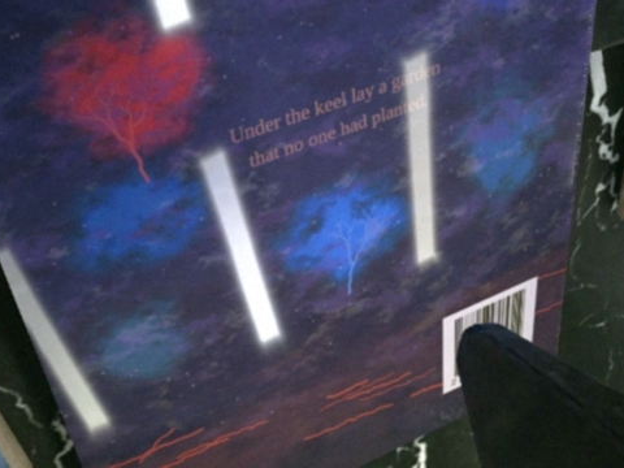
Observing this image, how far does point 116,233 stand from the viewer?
183mm

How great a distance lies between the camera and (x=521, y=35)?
206 mm

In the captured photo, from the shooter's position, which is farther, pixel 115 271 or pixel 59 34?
pixel 115 271

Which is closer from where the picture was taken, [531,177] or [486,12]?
[486,12]

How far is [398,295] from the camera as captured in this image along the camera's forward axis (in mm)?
233

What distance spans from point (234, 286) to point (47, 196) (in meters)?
0.052

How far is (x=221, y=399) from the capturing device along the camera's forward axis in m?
0.223

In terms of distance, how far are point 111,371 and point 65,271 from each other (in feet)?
0.104

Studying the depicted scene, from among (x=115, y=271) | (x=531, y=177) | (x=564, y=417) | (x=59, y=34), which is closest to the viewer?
(x=564, y=417)

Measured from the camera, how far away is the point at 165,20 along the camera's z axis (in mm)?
163

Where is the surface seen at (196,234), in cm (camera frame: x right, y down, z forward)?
(-2.5, 0.0, 19.2)

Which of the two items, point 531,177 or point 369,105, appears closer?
point 369,105

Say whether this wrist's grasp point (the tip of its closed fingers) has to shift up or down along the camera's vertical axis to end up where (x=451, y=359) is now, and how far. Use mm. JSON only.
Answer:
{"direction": "down", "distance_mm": 23}

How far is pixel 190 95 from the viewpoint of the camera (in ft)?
0.569

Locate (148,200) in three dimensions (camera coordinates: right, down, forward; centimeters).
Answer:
(-3.4, -0.7, 18.2)

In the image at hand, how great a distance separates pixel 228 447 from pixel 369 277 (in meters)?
0.060

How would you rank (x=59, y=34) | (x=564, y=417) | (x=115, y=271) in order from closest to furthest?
(x=564, y=417) → (x=59, y=34) → (x=115, y=271)

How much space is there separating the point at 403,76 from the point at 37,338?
0.099 m

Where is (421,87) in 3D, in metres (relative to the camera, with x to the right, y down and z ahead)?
(0.025, -0.033, 0.200)

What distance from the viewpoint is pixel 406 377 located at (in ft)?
0.830

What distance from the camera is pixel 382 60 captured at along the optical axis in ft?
0.625

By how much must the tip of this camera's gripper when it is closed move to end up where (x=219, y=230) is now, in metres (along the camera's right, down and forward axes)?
(-0.005, -0.015, 0.053)

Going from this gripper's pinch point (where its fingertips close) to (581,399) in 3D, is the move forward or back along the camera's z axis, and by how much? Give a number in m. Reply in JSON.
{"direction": "back", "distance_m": 0.034}

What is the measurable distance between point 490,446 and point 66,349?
100 millimetres

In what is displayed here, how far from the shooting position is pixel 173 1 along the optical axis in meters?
0.162

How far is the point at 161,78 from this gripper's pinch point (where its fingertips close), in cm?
5.4
